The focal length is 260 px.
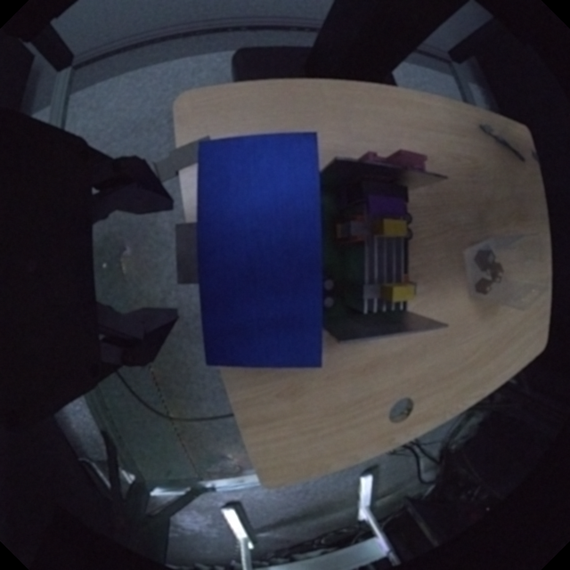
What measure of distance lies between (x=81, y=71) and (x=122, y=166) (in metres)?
1.33

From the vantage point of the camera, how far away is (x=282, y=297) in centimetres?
16.0

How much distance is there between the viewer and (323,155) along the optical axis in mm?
299

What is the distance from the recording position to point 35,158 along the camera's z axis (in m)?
0.04

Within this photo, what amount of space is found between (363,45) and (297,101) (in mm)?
299

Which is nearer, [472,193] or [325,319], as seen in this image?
[325,319]

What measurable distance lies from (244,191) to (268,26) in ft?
3.98

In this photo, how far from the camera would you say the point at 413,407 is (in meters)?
0.37

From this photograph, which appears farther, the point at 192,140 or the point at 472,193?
the point at 472,193

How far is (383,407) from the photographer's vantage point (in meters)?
0.36

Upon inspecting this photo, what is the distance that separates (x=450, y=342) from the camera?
371 millimetres

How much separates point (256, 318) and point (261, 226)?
0.06 meters

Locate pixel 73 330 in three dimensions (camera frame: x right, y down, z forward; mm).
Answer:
(-61, 13, 59)

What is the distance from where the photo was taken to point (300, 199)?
0.501 ft

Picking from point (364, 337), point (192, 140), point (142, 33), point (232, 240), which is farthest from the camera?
point (142, 33)

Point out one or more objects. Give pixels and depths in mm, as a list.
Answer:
- clip (377, 227): 233 mm
- case (255, 190): 153 mm
- clear plastic container (490, 276): 309 mm

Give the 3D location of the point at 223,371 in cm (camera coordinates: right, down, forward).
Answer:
(-7.5, 10.6, 30.6)

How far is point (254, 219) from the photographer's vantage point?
0.510 feet
